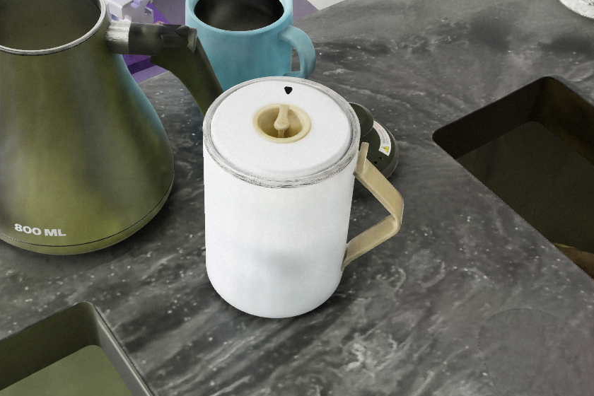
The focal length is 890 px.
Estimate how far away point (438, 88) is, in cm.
74.0
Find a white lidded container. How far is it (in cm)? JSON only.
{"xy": [295, 229], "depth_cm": 52.0}
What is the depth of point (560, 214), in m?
0.930
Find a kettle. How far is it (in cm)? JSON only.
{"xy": [85, 160], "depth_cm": 57.6}
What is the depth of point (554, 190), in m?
0.926
